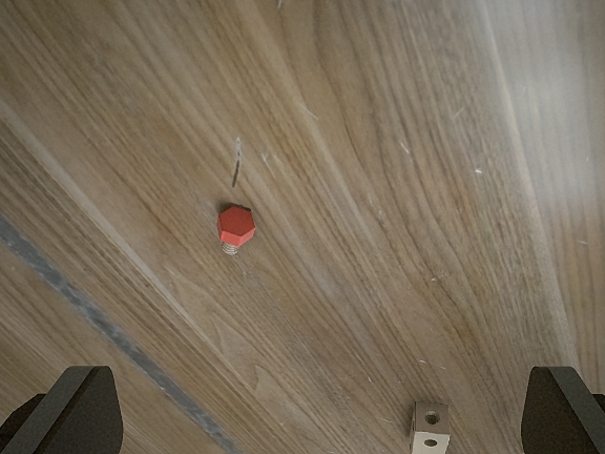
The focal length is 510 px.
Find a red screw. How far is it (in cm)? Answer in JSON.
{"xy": [232, 223], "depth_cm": 33.1}
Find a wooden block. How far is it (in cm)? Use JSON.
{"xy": [428, 437], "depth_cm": 43.7}
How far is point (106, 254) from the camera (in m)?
0.387
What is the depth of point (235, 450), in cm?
55.2
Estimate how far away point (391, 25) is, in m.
0.258
